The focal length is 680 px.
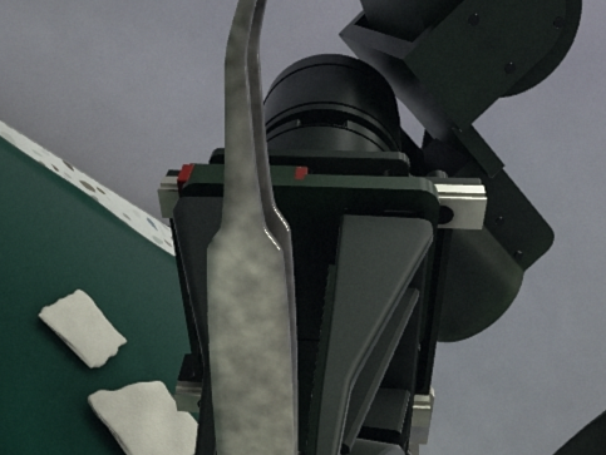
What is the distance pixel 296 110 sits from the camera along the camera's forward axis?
233 millimetres

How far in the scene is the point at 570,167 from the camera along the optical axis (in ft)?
1.97

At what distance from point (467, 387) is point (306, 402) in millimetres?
395

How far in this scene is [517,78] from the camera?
233 millimetres

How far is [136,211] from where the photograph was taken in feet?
2.33

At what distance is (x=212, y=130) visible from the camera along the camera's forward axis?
771 millimetres

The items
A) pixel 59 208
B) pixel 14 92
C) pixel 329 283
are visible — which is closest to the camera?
pixel 329 283

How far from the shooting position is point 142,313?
50.8 centimetres

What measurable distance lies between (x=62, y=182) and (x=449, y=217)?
0.49m

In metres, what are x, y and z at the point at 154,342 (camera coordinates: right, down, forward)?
(-0.106, 0.083, 0.487)

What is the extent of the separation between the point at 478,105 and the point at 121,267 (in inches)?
15.09

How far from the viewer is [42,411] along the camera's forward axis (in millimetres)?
329

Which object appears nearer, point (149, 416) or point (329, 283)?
point (329, 283)

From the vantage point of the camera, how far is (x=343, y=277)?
0.14 metres

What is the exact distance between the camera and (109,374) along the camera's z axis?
405 mm

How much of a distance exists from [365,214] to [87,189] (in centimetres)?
53.4

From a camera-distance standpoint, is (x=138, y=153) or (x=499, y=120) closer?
(x=499, y=120)

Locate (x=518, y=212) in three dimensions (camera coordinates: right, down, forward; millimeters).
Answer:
(88, -6, 278)

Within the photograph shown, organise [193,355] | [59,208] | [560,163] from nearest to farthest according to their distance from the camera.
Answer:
[193,355] < [59,208] < [560,163]

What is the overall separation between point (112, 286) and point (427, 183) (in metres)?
0.39

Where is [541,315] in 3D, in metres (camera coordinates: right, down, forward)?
(0.193, 0.071, 0.555)

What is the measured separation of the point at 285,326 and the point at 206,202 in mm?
77

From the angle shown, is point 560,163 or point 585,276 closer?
point 585,276
